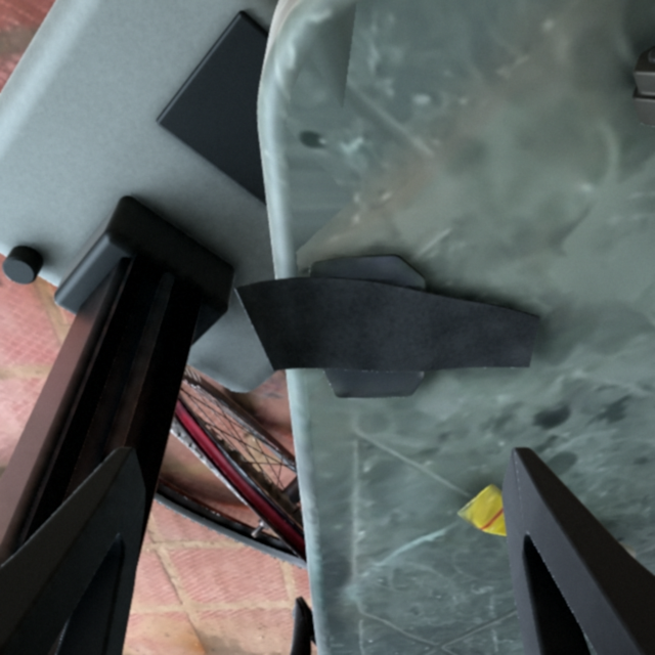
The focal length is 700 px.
The depth at the black sandpaper strip at <500, 336> is 25.4 centimetres.
Measured from the camera, the spot at <200, 18> is 67.1 centimetres away.
The bicycle at <185, 421> has a depth from the camera of 85.9 centimetres.
The depth at the spot at <473, 515> is 32.1 centimetres.
Comparing the spot at <234, 28> and the spot at <621, 80>, the smaller distance from the camera belongs to the spot at <621, 80>.
